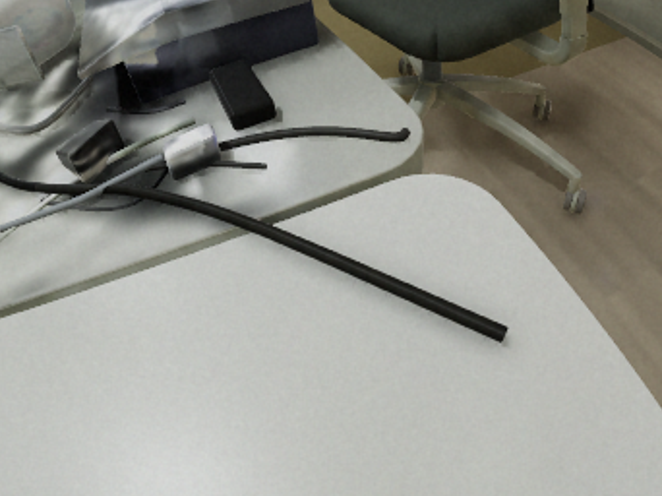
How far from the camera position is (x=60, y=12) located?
0.341 m

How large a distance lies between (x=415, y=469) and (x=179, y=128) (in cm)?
20.5

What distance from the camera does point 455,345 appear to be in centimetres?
16.7

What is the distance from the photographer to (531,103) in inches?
54.66

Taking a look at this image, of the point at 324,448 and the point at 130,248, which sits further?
the point at 130,248

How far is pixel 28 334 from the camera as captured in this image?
0.185m

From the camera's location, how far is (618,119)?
1.300m

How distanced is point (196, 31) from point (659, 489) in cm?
30.5

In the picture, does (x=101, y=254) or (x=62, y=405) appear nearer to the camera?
(x=62, y=405)

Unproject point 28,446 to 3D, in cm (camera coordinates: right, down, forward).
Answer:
(-10.8, 7.8, 15.2)

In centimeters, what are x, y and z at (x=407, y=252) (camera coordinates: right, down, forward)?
(3.0, 0.2, 19.5)

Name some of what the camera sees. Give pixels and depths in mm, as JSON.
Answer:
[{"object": "white plug", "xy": [184, 155], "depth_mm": 228}]

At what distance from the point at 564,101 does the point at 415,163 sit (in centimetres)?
138.4

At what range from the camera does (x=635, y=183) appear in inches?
44.84

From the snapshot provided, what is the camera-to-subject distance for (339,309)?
0.597 feet

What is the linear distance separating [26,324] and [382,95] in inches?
8.41

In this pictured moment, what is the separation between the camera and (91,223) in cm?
22.5
